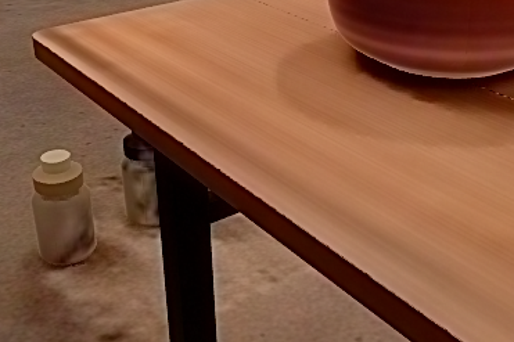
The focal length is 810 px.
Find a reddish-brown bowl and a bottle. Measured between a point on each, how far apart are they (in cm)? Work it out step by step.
Reddish-brown bowl: pixel (513, 15), depth: about 36.3 cm
Bottle: pixel (68, 234), depth: about 101.7 cm
Offset in the image plane: about 42.0 cm
Depth offset = 101.7 - 36.3 = 65.4 cm
Straight-line distance = sqrt(offset in the image plane^2 + depth offset^2) = sqrt(42.0^2 + 65.4^2) = 77.7 cm
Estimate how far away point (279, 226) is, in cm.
29.2
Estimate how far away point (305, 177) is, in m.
0.312
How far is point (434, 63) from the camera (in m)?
0.379
